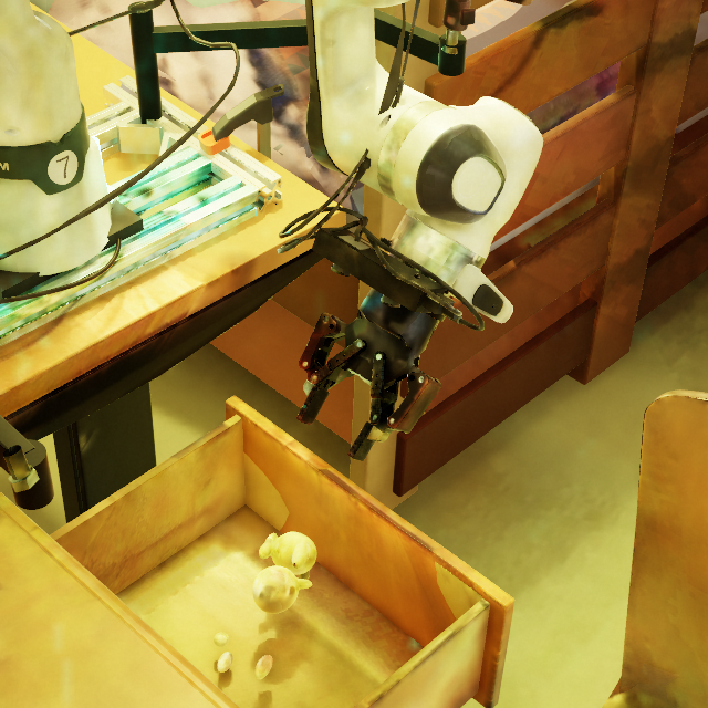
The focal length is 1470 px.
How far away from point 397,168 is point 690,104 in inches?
45.06

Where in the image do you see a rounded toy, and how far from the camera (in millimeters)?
(287, 556), 1345 millimeters

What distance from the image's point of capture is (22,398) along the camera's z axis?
4.577ft

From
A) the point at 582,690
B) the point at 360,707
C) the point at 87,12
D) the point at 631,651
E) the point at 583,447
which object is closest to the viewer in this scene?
the point at 360,707

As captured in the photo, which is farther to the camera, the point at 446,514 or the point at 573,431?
the point at 573,431

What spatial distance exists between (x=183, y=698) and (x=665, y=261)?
1.609 m

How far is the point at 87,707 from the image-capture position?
1.096 metres

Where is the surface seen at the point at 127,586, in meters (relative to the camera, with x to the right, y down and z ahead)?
(-0.216, 0.222, 1.405)

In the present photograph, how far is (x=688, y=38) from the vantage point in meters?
2.154

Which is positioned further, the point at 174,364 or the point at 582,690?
the point at 582,690

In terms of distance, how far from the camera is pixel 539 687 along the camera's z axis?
205.3cm

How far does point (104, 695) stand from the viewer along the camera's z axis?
3.622 feet

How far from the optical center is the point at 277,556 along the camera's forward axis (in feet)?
4.432

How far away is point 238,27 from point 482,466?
39.40 inches

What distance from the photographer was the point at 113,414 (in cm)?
153.2

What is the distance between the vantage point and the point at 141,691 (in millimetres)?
1107

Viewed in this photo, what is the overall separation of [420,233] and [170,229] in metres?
0.299

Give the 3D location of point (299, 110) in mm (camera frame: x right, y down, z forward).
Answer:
(-75, -336, 2022)
